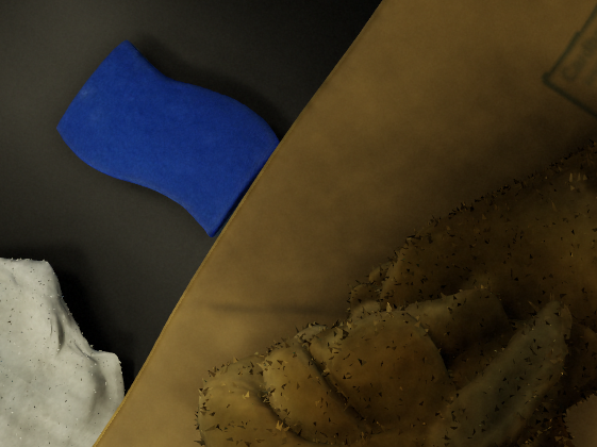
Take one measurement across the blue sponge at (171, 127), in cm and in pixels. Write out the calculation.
Physical size ≈ 6.4 cm
Edge pixels: (138, 184), (196, 85)
Size in the image = √((196 - 138)² + (184 - 85)²) = 115 px
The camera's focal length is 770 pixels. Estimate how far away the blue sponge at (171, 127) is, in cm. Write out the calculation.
Distance from the camera = focal length · physical size / size in the image = 770 · 6.4 / 115 = 42.9 cm
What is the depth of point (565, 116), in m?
0.18
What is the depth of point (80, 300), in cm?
44.3
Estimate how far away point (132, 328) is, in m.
0.44
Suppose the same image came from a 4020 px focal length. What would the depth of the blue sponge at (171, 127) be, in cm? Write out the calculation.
Distance from the camera = focal length · physical size / size in the image = 4020 · 6.4 / 115 = 223.7 cm
